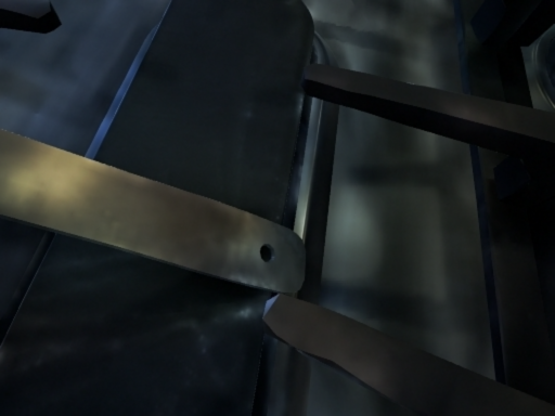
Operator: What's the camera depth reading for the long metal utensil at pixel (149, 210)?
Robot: 7.0 centimetres
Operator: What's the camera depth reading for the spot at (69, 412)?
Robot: 7.7 centimetres
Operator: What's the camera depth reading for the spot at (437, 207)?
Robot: 15.1 centimetres
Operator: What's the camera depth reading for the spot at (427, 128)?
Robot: 7.6 centimetres
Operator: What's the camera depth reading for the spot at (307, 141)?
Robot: 14.5 centimetres
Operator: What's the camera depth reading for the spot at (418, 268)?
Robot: 13.7 centimetres
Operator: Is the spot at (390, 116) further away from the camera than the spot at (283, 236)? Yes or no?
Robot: no
